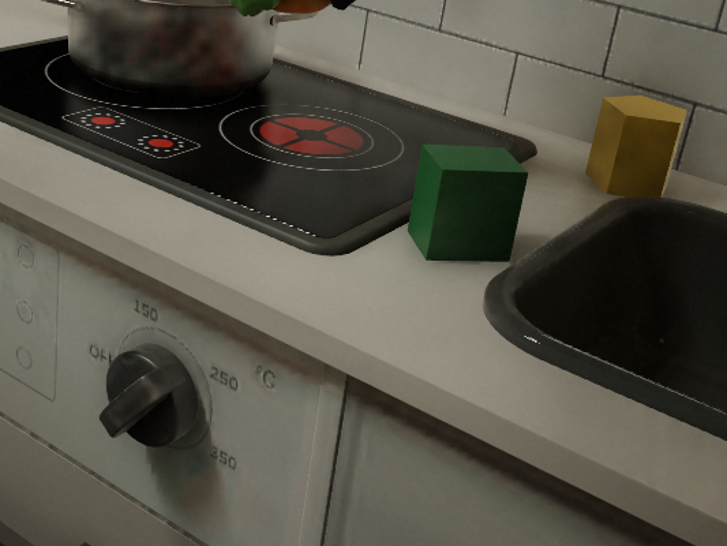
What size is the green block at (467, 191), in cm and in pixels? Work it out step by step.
Physical size ≈ 4.6 cm
Edges: (463, 260), (471, 146)
Apparent size = √((471 - 463)² + (260 - 146)²) = 114 px
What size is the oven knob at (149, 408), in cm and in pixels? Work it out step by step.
Physical size ≈ 4.2 cm
Edges: (143, 444), (160, 345)
Apparent size = √((160 - 143)² + (444 - 345)²) = 100 px
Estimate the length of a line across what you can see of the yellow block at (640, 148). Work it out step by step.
Physical size ≈ 3.9 cm
Edges: (593, 136), (674, 158)
Apparent size = √((674 - 593)² + (158 - 136)²) = 84 px
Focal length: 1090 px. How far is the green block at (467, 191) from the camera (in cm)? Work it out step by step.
Depth = focal length × physical size / apparent size = 1090 × 4.6 / 114 = 44.0 cm
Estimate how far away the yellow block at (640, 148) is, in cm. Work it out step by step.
Depth = focal length × physical size / apparent size = 1090 × 3.9 / 84 = 50.6 cm
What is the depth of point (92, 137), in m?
0.498
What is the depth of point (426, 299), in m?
0.396
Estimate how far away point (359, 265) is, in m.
0.415
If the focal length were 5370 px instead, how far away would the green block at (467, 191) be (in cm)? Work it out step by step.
Depth = focal length × physical size / apparent size = 5370 × 4.6 / 114 = 216.7 cm
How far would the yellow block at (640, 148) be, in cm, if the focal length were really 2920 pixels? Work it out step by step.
Depth = focal length × physical size / apparent size = 2920 × 3.9 / 84 = 135.6 cm
